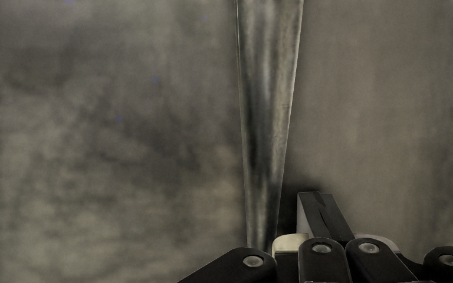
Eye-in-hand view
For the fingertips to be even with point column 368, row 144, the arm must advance 0.8 cm.
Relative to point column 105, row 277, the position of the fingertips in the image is higher.
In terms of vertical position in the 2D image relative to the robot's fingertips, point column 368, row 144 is further up.
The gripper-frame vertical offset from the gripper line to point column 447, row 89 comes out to 4.3 cm up.
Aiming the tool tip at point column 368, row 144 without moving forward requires 2.0 cm right and 2.5 cm up.
